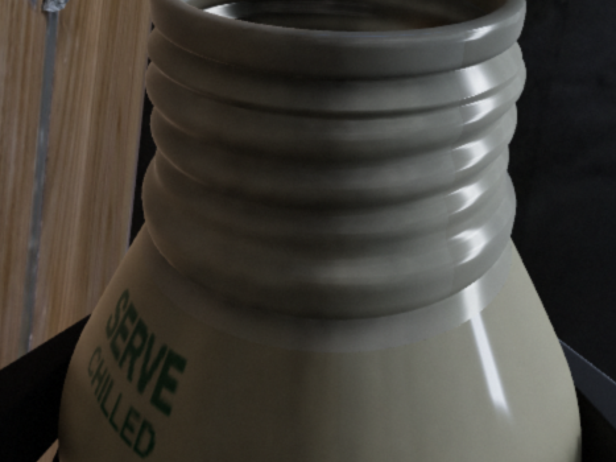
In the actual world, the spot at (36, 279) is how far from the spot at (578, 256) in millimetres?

Looks like 554 mm.

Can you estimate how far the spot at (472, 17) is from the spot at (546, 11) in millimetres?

Just about 690 mm.

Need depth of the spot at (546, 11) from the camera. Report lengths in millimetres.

Depth: 690 mm.

